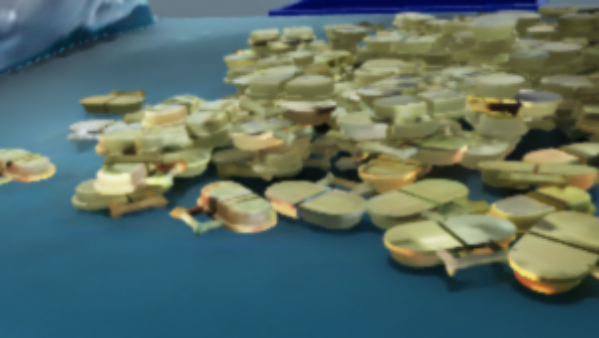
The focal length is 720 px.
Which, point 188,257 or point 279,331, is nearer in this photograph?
point 279,331

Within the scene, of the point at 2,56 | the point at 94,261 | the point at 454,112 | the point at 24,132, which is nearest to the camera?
the point at 94,261

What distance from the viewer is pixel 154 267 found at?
0.370 feet

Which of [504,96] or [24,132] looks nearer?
[504,96]

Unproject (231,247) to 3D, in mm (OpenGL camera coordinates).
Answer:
(-11, -13, -119)

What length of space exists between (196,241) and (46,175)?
5.4 cm

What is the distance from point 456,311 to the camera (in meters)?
0.098

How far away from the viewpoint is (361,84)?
0.621ft

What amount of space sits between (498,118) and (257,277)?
7.3cm

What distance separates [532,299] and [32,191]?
0.101 metres

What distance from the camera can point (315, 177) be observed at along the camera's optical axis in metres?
0.150

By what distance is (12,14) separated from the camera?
275 mm

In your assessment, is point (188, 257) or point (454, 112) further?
point (454, 112)

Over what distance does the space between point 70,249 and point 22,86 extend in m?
0.154

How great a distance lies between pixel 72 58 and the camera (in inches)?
12.02

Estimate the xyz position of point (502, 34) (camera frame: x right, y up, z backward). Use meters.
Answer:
(0.047, 0.031, -0.176)

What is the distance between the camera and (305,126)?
0.477 ft

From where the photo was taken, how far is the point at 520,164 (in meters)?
0.141

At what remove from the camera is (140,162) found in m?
0.138

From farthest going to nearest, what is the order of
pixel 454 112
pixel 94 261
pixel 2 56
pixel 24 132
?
pixel 2 56 > pixel 24 132 > pixel 454 112 > pixel 94 261

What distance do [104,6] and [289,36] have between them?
15.8 cm

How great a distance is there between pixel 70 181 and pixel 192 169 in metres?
0.028

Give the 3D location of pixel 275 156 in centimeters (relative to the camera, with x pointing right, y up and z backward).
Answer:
(-0.5, 0.2, -14.0)
